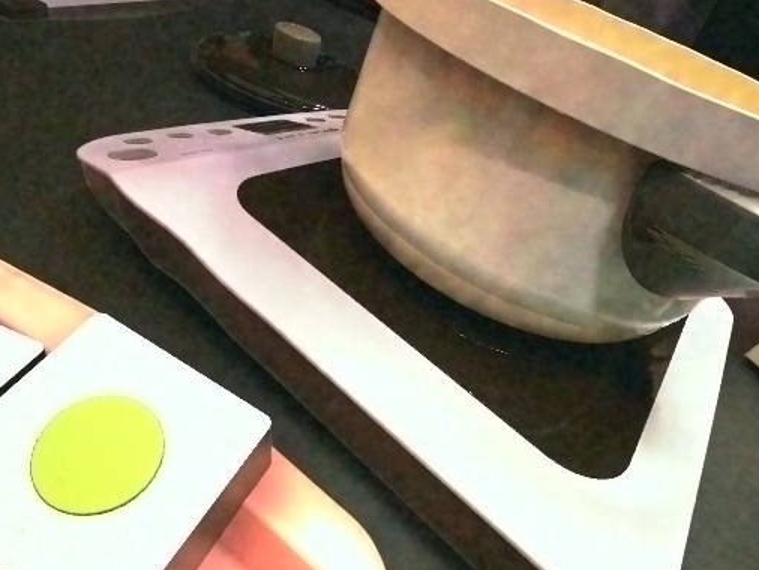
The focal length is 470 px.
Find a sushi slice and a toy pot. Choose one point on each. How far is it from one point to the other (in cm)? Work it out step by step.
Sushi slice: at (104, 515), depth ≈ 6.5 cm
Toy pot: at (470, 92), depth ≈ 8.0 cm
Gap in the image plane ≈ 8.7 cm
Depth gap = 8.0 - 6.5 = 1.5 cm
Distance = √(gap in the image plane² + depth gap²) = √(8.7² + 1.5²) = 8.8 cm
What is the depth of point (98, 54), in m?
0.234
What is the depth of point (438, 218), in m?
0.092
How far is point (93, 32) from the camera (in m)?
0.251
